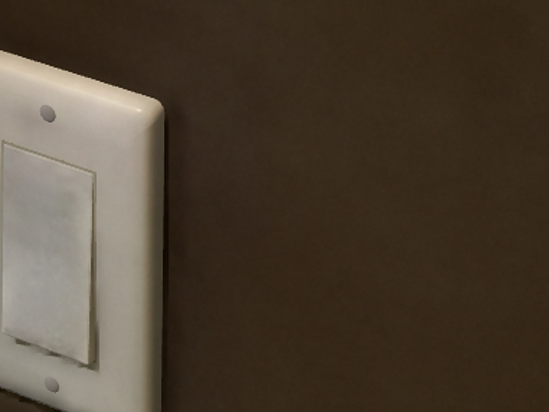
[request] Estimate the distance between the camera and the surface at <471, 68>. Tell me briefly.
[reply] 0.786 meters or so.
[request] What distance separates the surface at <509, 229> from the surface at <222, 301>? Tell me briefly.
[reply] Somewhere around 0.104 meters.
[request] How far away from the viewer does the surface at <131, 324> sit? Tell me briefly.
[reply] 0.881 meters from the camera.
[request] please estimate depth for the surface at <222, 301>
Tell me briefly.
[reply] Close to 0.869 meters.
